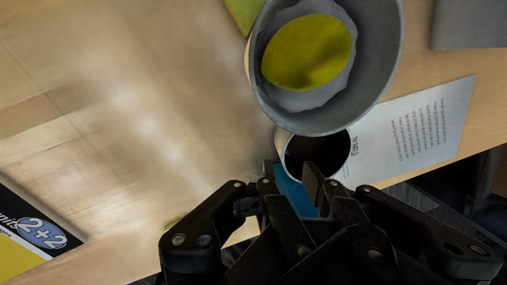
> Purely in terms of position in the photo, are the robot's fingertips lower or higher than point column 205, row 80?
lower
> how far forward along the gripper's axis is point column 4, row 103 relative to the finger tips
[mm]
43 millimetres
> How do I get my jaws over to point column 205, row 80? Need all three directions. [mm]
left: 84 millimetres; up: 76 millimetres; forward: 70 millimetres
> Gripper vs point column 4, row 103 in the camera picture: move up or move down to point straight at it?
up
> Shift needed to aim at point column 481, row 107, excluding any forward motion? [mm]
right: 316 millimetres; up: 38 millimetres
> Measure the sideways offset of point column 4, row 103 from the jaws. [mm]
left: 286 millimetres
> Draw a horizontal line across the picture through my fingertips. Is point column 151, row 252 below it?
yes
